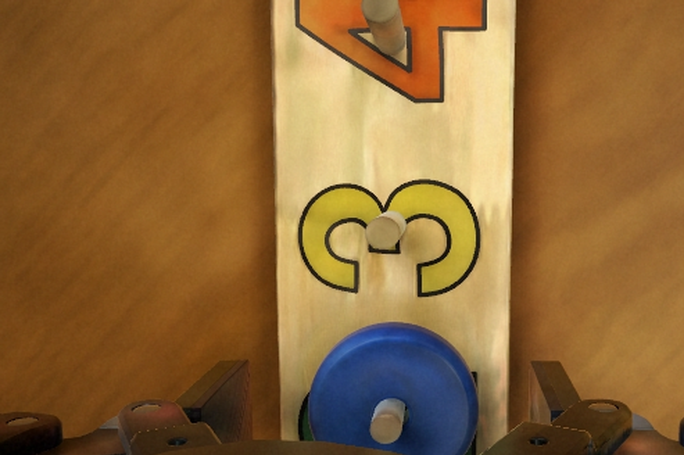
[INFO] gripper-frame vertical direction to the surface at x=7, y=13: up
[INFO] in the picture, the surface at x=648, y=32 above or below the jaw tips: above
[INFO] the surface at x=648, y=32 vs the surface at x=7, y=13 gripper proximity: surface at x=648, y=32
